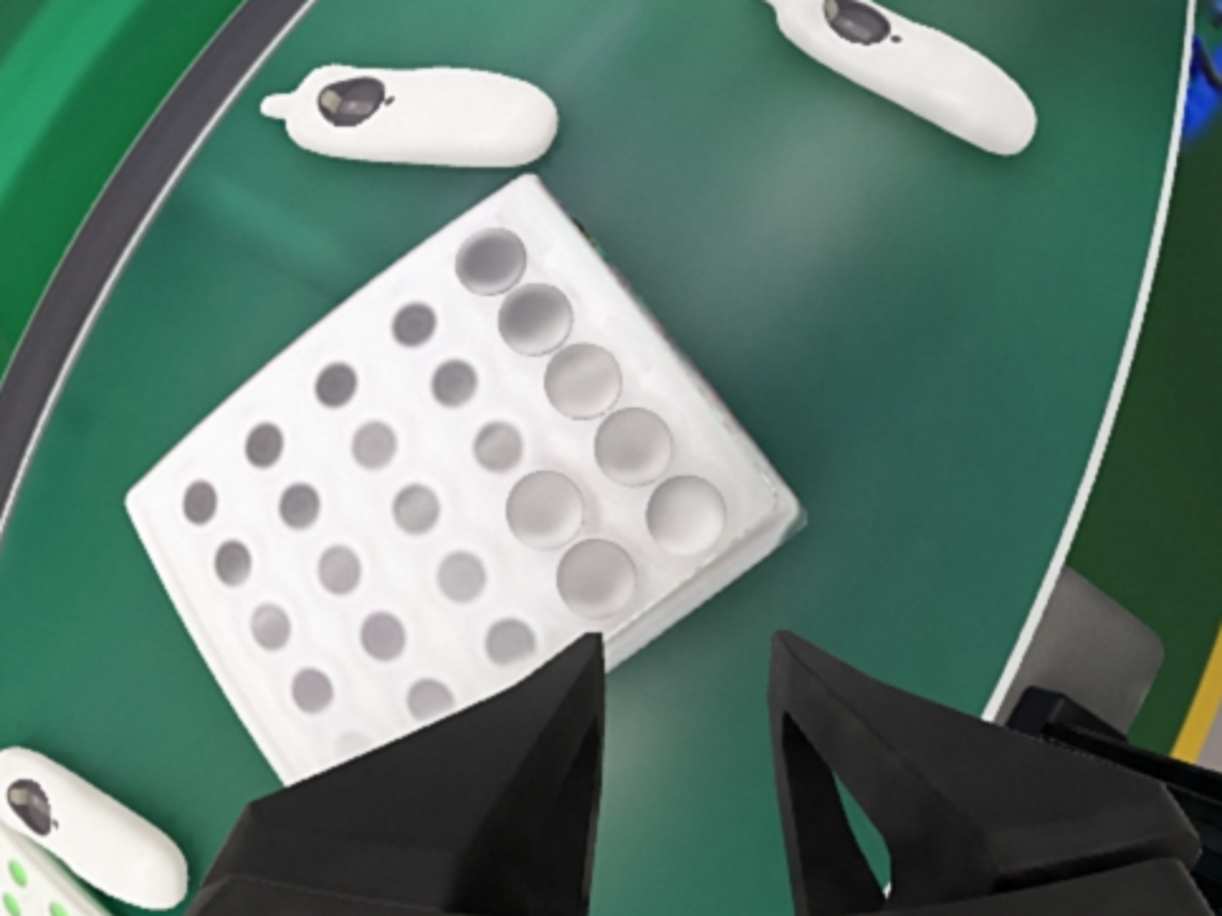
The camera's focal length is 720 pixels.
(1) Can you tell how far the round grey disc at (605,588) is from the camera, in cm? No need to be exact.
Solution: It's roughly 17 cm from the lens.
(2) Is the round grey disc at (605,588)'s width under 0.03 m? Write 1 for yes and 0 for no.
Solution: 1
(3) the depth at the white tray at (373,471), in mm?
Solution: Its depth is about 179 mm.
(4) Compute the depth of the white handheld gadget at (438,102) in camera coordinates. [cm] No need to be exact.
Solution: Its depth is about 20 cm.
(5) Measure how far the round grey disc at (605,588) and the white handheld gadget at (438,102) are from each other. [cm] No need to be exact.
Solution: roughly 16 cm
